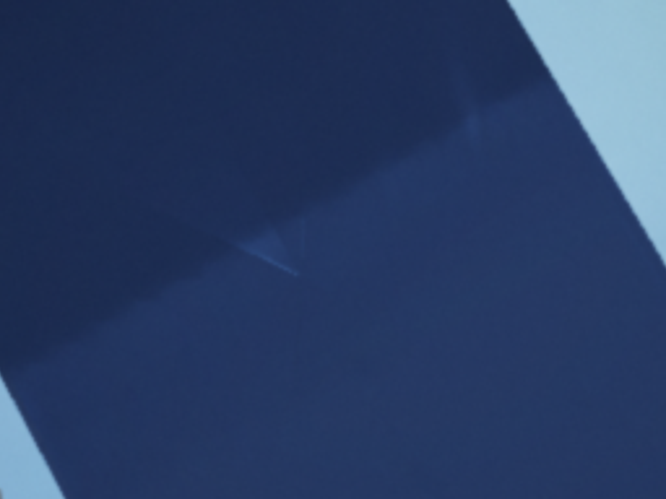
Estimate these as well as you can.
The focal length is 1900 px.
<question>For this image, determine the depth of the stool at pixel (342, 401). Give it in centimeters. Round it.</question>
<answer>~64cm</answer>
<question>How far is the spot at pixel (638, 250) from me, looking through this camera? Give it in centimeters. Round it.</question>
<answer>~63cm</answer>
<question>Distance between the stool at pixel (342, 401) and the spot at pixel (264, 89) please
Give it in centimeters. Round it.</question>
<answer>~11cm</answer>
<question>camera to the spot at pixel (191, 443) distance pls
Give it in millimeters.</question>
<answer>~646mm</answer>
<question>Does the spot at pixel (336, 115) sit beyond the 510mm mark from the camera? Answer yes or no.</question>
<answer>yes</answer>
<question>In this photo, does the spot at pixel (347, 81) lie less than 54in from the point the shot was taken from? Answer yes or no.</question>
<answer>yes</answer>
